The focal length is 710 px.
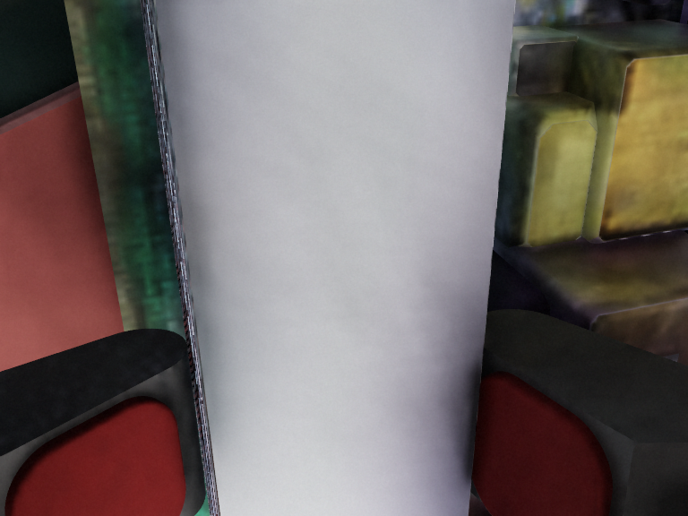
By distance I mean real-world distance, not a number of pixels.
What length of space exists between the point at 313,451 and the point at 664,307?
7.9 cm

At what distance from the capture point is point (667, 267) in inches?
6.10

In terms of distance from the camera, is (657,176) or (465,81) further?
(657,176)

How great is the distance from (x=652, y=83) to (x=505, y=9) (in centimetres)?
7.0

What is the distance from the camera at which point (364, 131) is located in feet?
0.319

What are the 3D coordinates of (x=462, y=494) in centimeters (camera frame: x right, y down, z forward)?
(2.3, 4.6, 13.6)

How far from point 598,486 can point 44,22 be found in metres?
0.163

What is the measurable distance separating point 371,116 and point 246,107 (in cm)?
1.7

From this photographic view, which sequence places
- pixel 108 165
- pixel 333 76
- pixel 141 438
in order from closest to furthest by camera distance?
pixel 333 76, pixel 141 438, pixel 108 165

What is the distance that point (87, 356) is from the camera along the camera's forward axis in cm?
12.9

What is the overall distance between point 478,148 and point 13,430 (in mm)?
83

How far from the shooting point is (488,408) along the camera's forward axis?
0.127 meters

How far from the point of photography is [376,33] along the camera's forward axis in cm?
9.2

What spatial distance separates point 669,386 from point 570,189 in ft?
0.192

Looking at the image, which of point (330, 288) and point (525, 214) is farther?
point (525, 214)

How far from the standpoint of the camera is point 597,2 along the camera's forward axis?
0.176 meters

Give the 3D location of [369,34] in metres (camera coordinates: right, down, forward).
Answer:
(0.003, -0.029, 0.092)

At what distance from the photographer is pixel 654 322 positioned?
146 mm

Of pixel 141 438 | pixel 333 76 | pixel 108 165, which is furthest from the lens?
pixel 108 165

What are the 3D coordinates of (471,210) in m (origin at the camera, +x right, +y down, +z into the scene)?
(0.020, -0.007, 0.108)

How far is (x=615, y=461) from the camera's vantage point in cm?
10.6

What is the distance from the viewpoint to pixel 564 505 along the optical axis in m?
0.114

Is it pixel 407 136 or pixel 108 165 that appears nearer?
pixel 407 136
